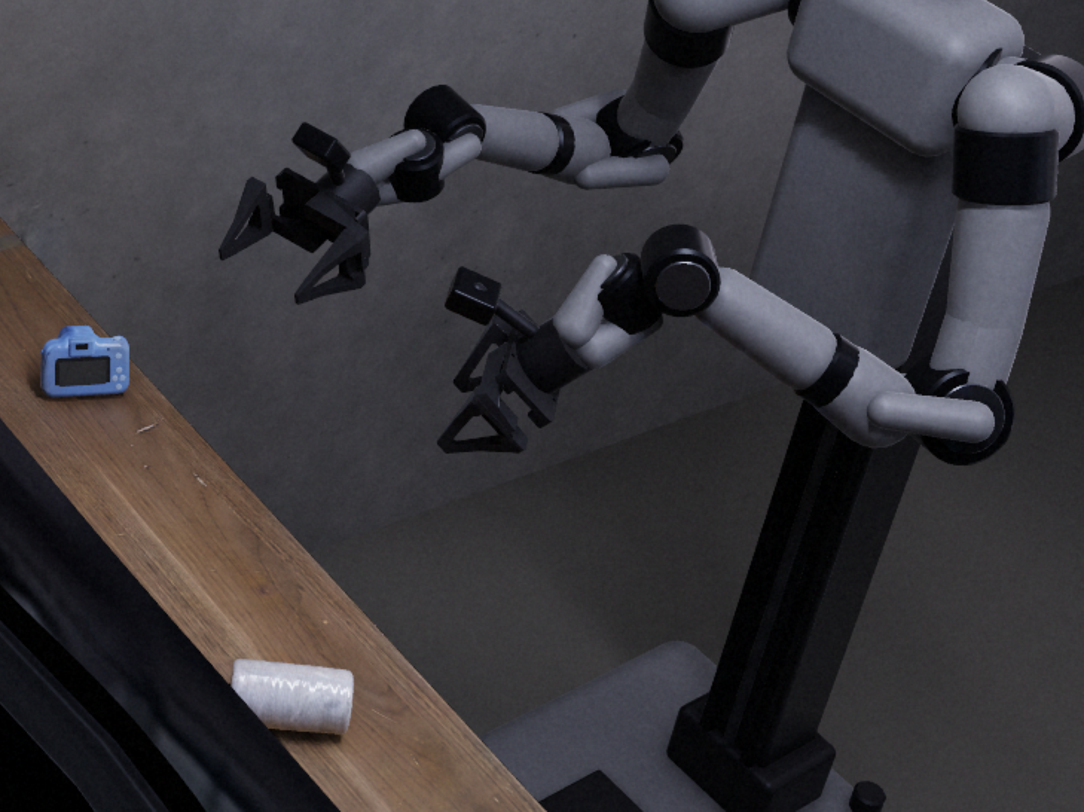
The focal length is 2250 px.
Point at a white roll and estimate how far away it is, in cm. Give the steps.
Location: (321, 695)
Endpoints: (287, 730), (293, 663)
Size in the image = √((293 - 287)² + (730 - 663)²) = 67 px
True size ≈ 5.2 cm
Distance from the camera = focal length × true size / size in the image = 2250 × 5.2 / 67 = 174.6 cm
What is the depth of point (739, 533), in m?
3.476
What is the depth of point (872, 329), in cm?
220.0
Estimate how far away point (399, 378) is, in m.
3.183
